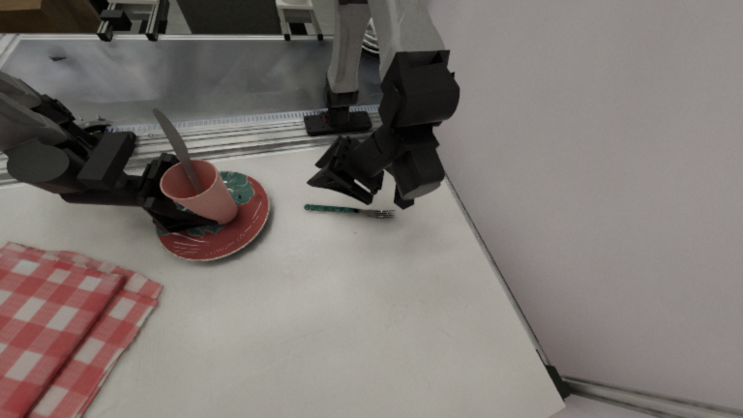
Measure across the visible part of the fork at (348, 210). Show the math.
Physical size ≈ 21.3 cm
Edges: (303, 206), (391, 215)
Size in the image = √((391 - 303)² + (215 - 206)²) = 88 px
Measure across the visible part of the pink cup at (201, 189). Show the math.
Physical size ≈ 8.7 cm
Edges: (190, 210), (215, 167)
Size in the image = √((215 - 190)² + (210 - 167)²) = 50 px
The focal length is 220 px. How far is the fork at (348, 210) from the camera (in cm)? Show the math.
Depth = focal length × physical size / size in the image = 220 × 21.3 / 88 = 53.2 cm
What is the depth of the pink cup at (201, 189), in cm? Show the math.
Depth = focal length × physical size / size in the image = 220 × 8.7 / 50 = 38.3 cm
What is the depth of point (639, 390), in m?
0.359
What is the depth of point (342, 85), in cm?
51.3
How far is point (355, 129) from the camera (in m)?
0.676
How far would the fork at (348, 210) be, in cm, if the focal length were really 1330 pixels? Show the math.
Depth = focal length × physical size / size in the image = 1330 × 21.3 / 88 = 321.9 cm
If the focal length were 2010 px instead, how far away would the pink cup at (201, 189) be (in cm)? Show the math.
Depth = focal length × physical size / size in the image = 2010 × 8.7 / 50 = 349.7 cm
